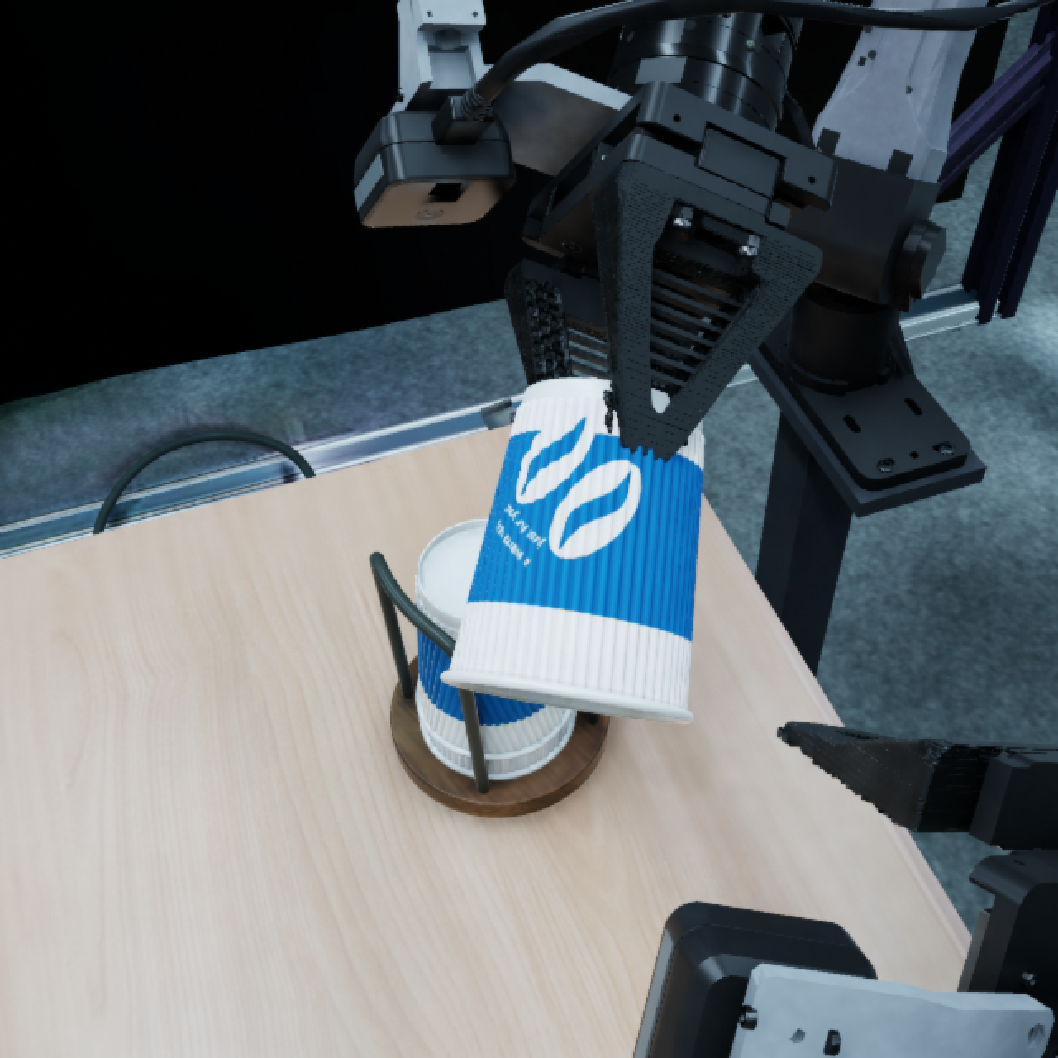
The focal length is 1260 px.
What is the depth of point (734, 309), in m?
0.37
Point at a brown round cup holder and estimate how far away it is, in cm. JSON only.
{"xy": [465, 795], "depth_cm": 57.9}
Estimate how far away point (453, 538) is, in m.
0.55
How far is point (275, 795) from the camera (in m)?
0.60
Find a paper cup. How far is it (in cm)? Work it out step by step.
Position in the image: (614, 609)
Edge pixels: (486, 527), (697, 562)
Span in pixels = √((697 - 486)² + (562 - 527)²) = 214 px
Real span ≈ 6.3 cm
Distance from the camera = focal length · real span / span in pixels = 1260 · 6.3 / 214 = 37.1 cm
